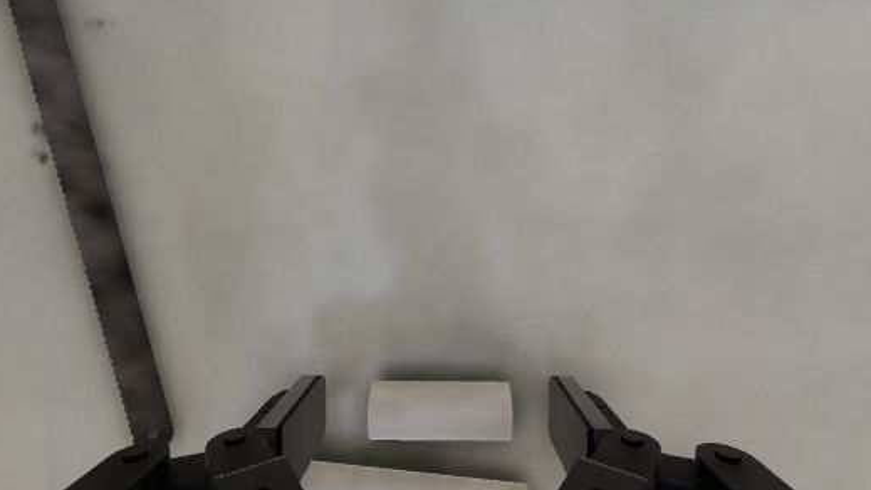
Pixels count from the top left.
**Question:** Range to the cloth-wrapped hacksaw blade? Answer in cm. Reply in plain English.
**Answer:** It's roughly 14.8 cm from the lens.

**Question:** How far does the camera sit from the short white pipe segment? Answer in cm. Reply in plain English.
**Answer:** It's about 13.8 cm away.

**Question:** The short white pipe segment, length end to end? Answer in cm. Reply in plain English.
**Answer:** Best guess, 4.8 cm.

